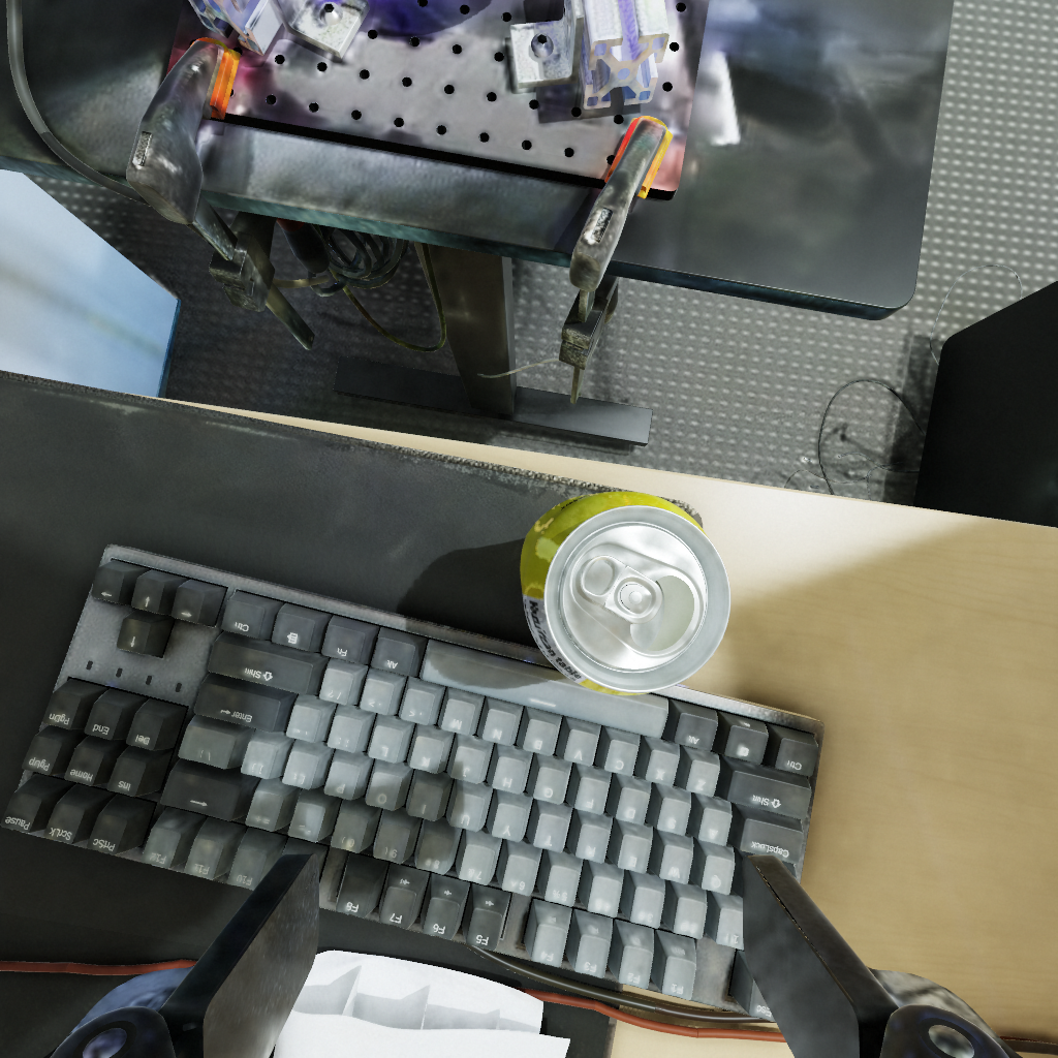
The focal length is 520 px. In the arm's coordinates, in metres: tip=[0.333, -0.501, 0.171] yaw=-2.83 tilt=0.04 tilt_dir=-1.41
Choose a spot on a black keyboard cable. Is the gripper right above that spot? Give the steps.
Black keyboard cable: at (625, 1000)
Spot straight below the gripper: (528, 701)
Gap right in the image ≈ 0.047 m
Gap up in the image ≈ -0.143 m
Image right, in the arm's axes = (cos(yaw), sin(yaw)) = (cos(-2.83), sin(-2.83)) = (-0.952, -0.307)
Image up, in the arm's axes = (-sin(yaw), cos(yaw)) = (0.307, -0.952)
Move = gap right × image right + gap up × image up = 0.047 × (-0.952, -0.307) + (-0.143) × (0.307, -0.952) = (-0.089, 0.122) m
Target = tip + move = (0.333, -0.501) + (-0.089, 0.122) = (0.244, -0.379) m
Length of the move = √((-0.089)² + 0.122²) = 0.151 m
Lined up (within 0.02 m)? 0.151 ≥ 0.02, so no
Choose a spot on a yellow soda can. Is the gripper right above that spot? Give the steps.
Yellow soda can: at (627, 616)
Spot straight below the gripper: (528, 701)
Gap right in the image ≈ 0.029 m
Gap up in the image ≈ 0.053 m
Image right, in the arm's axes = (cos(yaw), sin(yaw)) = (cos(-2.83), sin(-2.83)) = (-0.952, -0.307)
Image up, in the arm's axes = (-sin(yaw), cos(yaw)) = (0.307, -0.952)
Move = gap right × image right + gap up × image up = 0.029 × (-0.952, -0.307) + 0.053 × (0.307, -0.952) = (-0.011, -0.059) m
Target = tip + move = (0.333, -0.501) + (-0.011, -0.059) = (0.322, -0.560) m
Length of the move = √((-0.011)² + (-0.059)²) = 0.060 m
Lined up (within 0.02 m)? 0.060 ≥ 0.02, so no
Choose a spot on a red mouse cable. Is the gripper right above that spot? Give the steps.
Red mouse cable: at (685, 1031)
Spot straight below the gripper: (528, 701)
Gap right in the image ≈ 0.075 m
Gap up in the image ≈ -0.155 m
Image right, in the arm's axes = (cos(yaw), sin(yaw)) = (cos(-2.83), sin(-2.83)) = (-0.952, -0.307)
Image up, in the arm's axes = (-sin(yaw), cos(yaw)) = (0.307, -0.952)
Move = gap right × image right + gap up × image up = 0.075 × (-0.952, -0.307) + (-0.155) × (0.307, -0.952) = (-0.119, 0.125) m
Target = tip + move = (0.333, -0.501) + (-0.119, 0.125) = (0.214, -0.376) m
Length of the move = √((-0.119)² + 0.125²) = 0.173 m
Lined up (within 0.02 m)? 0.173 ≥ 0.02, so no
